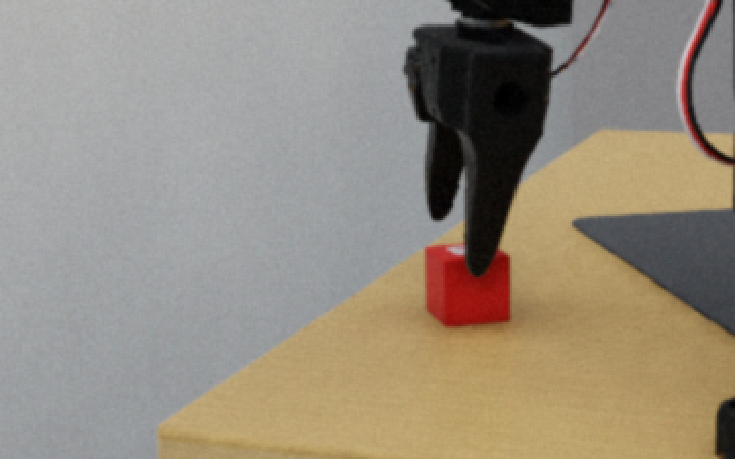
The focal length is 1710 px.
**What is the distance between the camera and the surface at (82, 143)? [centimeters] Just the number.**
97.1

**Which has the lower depth value, the surface at (307, 272) or the surface at (507, 129)?**
surface at (507, 129)

**How far from the camera would you say the surface at (376, 135) is? [centimeters] Just the number.**
142.3

**The surface at (611, 384) is how far from the camera? [centimeters] Just the number.**
64.6

**Tell me the distance from the viewpoint to the surface at (691, 62). [centimeters] Just the number.**
53.8

